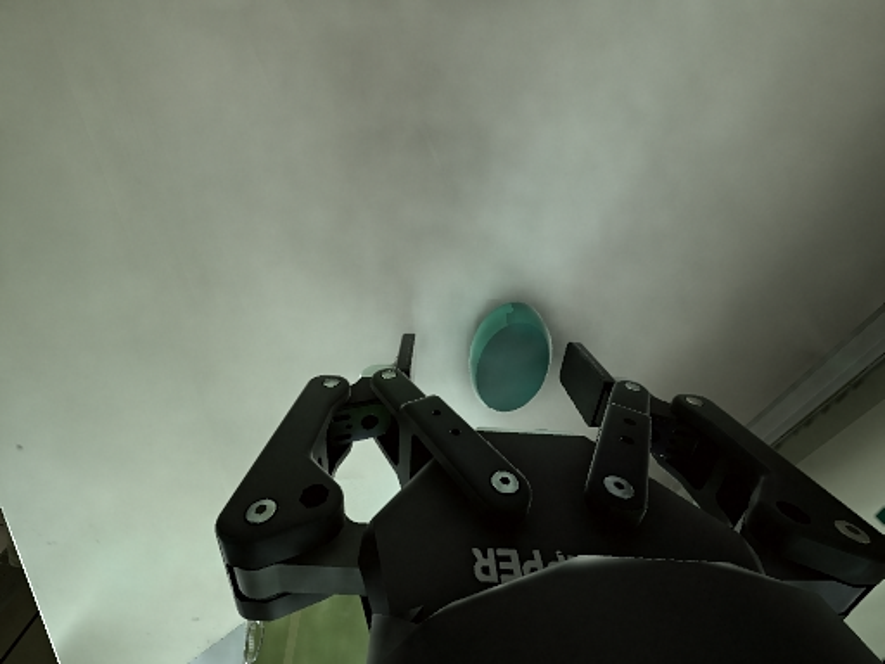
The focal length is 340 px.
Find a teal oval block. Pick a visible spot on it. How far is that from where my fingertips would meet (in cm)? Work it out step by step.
Where the fingertips would meet: at (487, 348), depth ≈ 17.3 cm
Teal oval block: at (519, 343), depth ≈ 16.1 cm
Forward = object depth - fingertip depth = 16.1 - 17.3 = -1.2 cm
Right of the fingertips ≈ 1.4 cm
Down from the fingertips ≈ -0.3 cm
Straight-line distance = √(forward² + right² + down²) = √((-1.2)² + 1.4² + (-0.3)²) = 1.9 cm
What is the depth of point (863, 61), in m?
0.12
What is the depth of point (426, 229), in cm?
15.0
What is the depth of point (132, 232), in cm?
15.1
